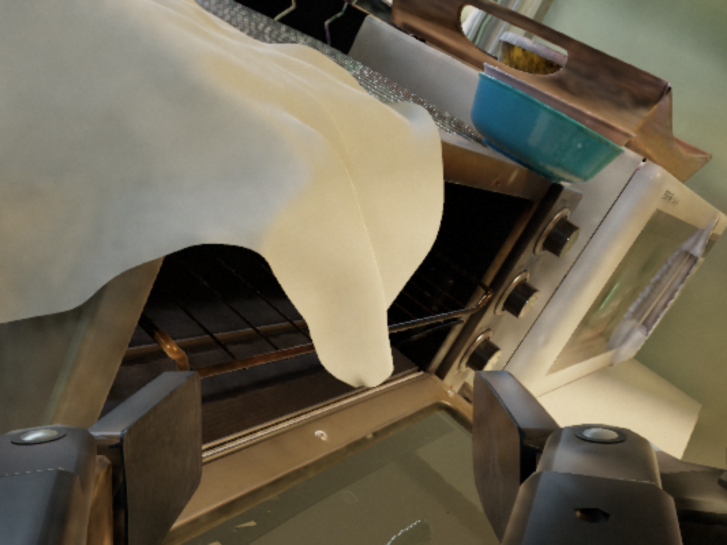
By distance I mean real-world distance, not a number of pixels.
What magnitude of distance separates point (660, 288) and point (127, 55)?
2.828 ft

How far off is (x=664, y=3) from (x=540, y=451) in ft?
4.164

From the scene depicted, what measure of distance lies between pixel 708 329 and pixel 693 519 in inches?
46.57

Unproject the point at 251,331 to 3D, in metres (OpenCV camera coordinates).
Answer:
(-0.074, 0.039, 0.413)

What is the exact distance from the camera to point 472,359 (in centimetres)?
52.6

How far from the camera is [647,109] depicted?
59.0 centimetres

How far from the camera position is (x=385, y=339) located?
190 millimetres

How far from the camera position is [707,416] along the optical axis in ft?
3.615

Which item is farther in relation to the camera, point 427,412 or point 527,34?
point 527,34

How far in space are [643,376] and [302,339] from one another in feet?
2.714

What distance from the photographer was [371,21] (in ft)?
2.418

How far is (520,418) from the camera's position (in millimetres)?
86

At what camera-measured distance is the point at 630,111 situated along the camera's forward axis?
23.65 inches

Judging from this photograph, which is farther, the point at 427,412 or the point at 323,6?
the point at 323,6

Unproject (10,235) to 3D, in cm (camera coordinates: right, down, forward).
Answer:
(-10.9, -1.2, 19.3)

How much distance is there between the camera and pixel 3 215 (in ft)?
0.627

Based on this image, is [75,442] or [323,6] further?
[323,6]
